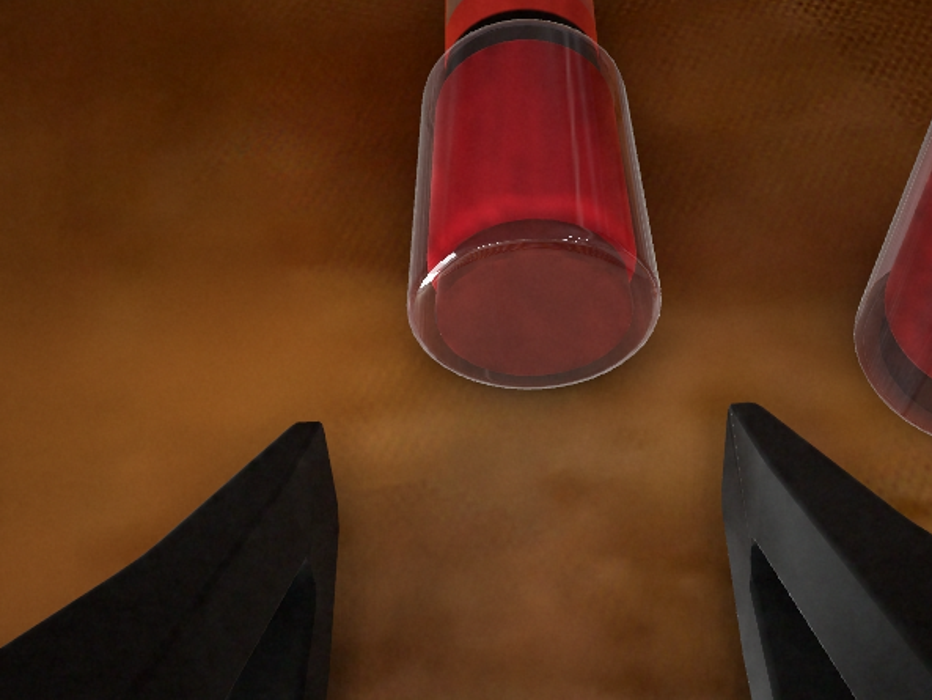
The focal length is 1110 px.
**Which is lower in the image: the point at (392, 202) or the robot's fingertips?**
The robot's fingertips.

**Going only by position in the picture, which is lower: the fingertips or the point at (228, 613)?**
The point at (228, 613).

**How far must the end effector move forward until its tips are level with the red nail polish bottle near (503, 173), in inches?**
0.9 inches.

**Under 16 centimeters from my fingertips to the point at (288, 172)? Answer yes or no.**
Yes.

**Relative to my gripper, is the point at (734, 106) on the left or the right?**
Right.

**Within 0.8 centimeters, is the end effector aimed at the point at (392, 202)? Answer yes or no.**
No.

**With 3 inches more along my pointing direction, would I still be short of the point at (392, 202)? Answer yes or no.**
No.

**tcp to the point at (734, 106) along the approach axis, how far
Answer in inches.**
2.7 inches.

